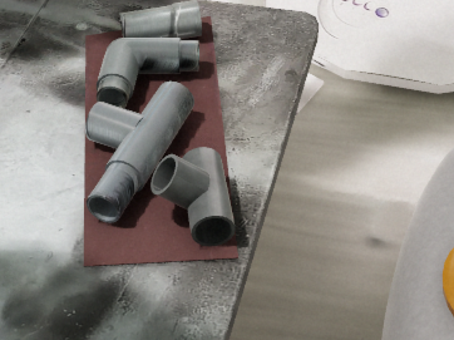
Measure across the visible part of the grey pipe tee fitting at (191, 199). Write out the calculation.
True size ≈ 5.4 cm
Opposite edges: (183, 157), (200, 244)
Size in the image = sqrt((200 - 183)^2 + (244 - 157)^2) = 89 px
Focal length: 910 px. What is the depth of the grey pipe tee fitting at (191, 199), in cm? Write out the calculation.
Distance from the camera = focal length * true size / size in the image = 910 * 5.4 / 89 = 55.2 cm
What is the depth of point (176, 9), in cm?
69.4
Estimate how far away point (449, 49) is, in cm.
107.1
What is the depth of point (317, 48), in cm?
110.6
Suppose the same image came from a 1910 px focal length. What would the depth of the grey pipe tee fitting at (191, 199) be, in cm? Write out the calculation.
Distance from the camera = focal length * true size / size in the image = 1910 * 5.4 / 89 = 115.9 cm
